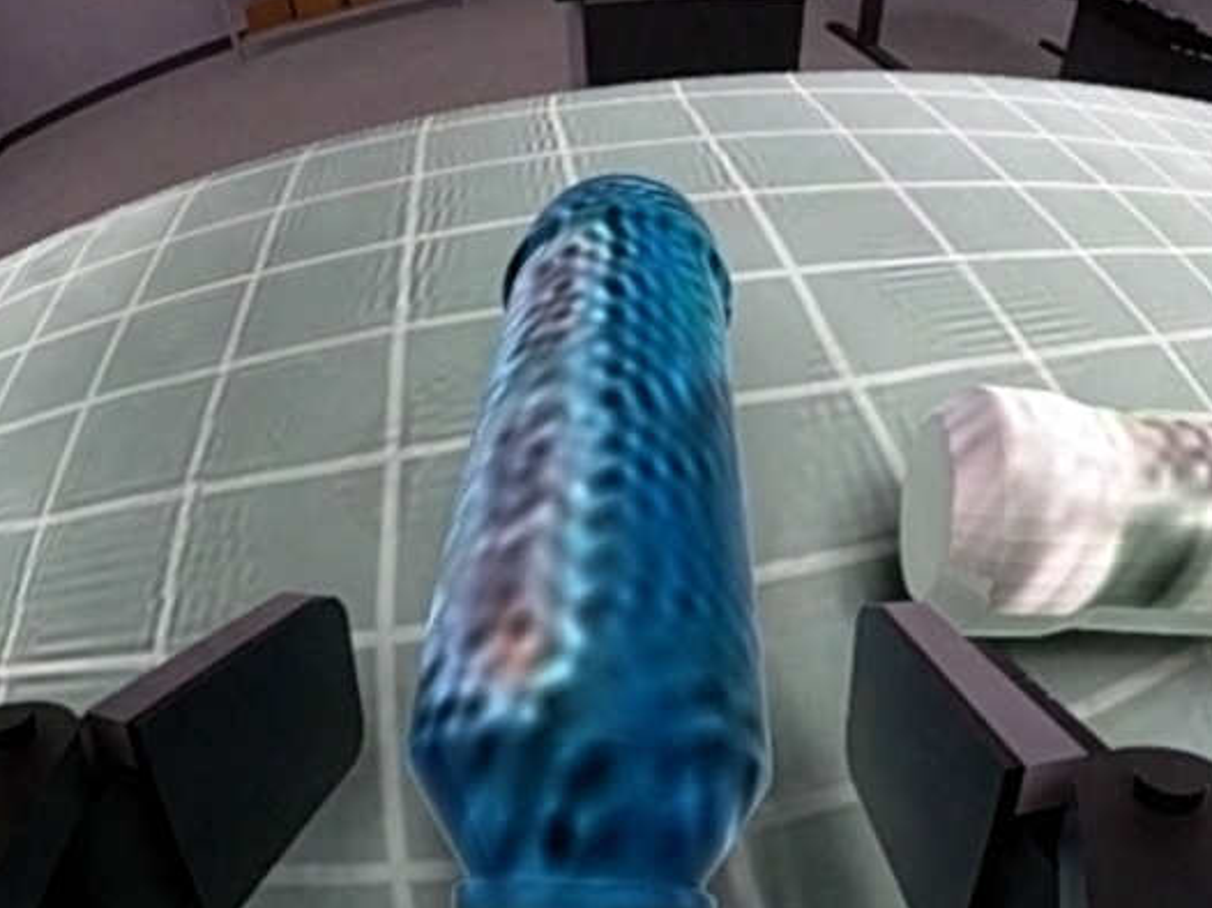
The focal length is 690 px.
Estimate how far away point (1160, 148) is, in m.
0.243
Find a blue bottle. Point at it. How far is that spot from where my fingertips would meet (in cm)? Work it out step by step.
Where the fingertips would meet: pixel (592, 693), depth ≈ 7.3 cm
Blue bottle: pixel (563, 655), depth ≈ 6.0 cm
Ahead = object depth − fingertip depth = 6.0 − 7.3 = -1.3 cm
Right of the fingertips ≈ -0.1 cm
Down from the fingertips ≈ -0.8 cm
Straight-line distance = √(ahead² + right² + down²) = √((-1.3)² + (-0.1)² + (-0.8)²) = 1.5 cm
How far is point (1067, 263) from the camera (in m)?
0.174
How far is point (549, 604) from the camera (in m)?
0.064
